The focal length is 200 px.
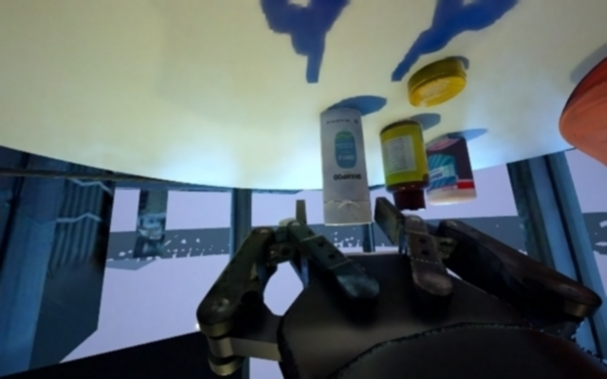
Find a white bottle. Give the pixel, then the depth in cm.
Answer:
(352, 179), 19.4 cm

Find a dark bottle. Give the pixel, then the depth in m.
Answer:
[395, 150], 0.235 m

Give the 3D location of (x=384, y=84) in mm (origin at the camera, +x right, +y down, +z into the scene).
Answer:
(71, -92, 175)

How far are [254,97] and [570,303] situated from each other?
0.218 m

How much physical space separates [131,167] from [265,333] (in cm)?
43.8

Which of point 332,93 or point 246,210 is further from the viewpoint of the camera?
point 246,210

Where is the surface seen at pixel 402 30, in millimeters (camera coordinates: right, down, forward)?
(62, -100, 126)

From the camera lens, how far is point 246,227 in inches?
44.45

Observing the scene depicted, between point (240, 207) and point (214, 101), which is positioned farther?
point (240, 207)

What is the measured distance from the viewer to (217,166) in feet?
1.264

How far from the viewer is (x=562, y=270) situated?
2.255 feet

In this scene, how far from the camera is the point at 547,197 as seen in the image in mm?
751

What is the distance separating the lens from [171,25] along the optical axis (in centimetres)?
11.7

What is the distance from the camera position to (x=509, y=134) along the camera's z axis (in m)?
0.290

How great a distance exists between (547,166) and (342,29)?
3.870 feet

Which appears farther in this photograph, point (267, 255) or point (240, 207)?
point (240, 207)

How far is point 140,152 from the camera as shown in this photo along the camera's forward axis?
301mm

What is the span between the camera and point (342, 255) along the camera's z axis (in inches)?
3.38

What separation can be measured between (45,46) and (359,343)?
0.774 feet
